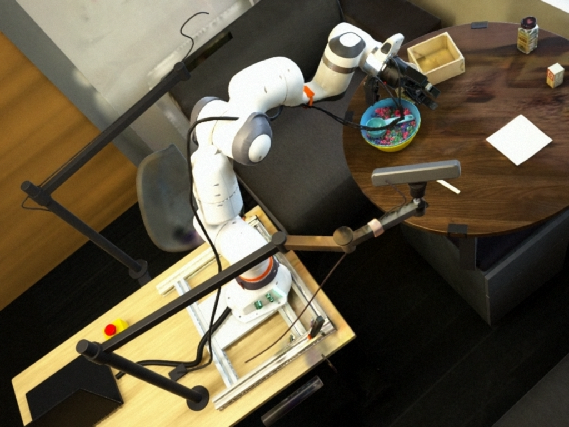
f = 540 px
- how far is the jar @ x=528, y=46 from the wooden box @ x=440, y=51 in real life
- Around 0.26 metres, point to point.
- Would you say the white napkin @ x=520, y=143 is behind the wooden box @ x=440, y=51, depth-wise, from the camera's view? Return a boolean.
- false
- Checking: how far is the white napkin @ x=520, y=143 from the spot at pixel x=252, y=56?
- About 1.39 metres.
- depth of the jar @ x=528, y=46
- Roughly 1.61 metres.
